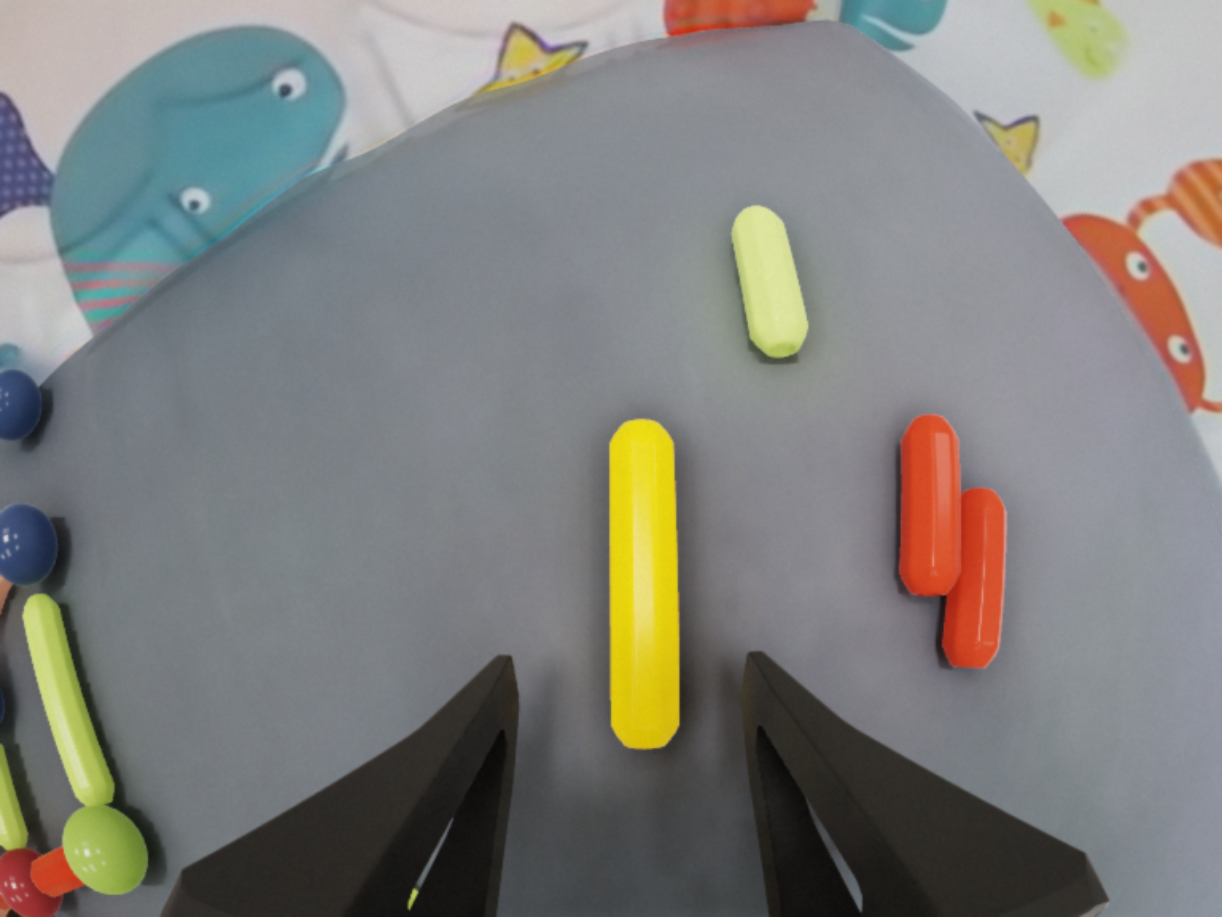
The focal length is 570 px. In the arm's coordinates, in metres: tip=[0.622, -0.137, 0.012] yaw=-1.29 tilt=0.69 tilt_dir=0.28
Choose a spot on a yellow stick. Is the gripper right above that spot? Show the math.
Yellow stick: at (649, 620)
Spot straight below the gripper: (628, 667)
Offset right in the image ~ 0.005 m
Offset up in the image ~ 0.012 m
Image right, in the arm's axes = (cos(yaw), sin(yaw)) = (cos(-1.29), sin(-1.29)) = (0.277, -0.961)
Image up, in the arm's axes = (-sin(yaw), cos(yaw)) = (0.961, 0.277)
Move = offset right * image right + offset up * image up = 0.005 * (0.277, -0.961) + 0.012 * (0.961, 0.277) = (0.013, -0.001) m
Goal = tip + move = (0.622, -0.137) + (0.013, -0.001) = (0.635, -0.138) m
Distance to move = sqrt(0.013**2 + (-0.001)**2) = 0.013 m
Lined up (within 0.02 m)? 0.013 < 0.02, so yes
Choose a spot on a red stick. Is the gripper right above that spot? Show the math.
Red stick: at (985, 553)
Spot straight below the gripper: (628, 667)
Offset right in the image ~ 0.104 m
Offset up in the image ~ 0.023 m
Image right, in the arm's axes = (cos(yaw), sin(yaw)) = (cos(-1.29), sin(-1.29)) = (0.277, -0.961)
Image up, in the arm's axes = (-sin(yaw), cos(yaw)) = (0.961, 0.277)
Move = offset right * image right + offset up * image up = 0.104 * (0.277, -0.961) + 0.023 * (0.961, 0.277) = (0.051, -0.094) m
Goal = tip + move = (0.622, -0.137) + (0.051, -0.094) = (0.673, -0.231) m
Distance to move = sqrt(0.051**2 + (-0.094)**2) = 0.107 m
Lined up (within 0.02 m)? 0.107 >= 0.02, so no
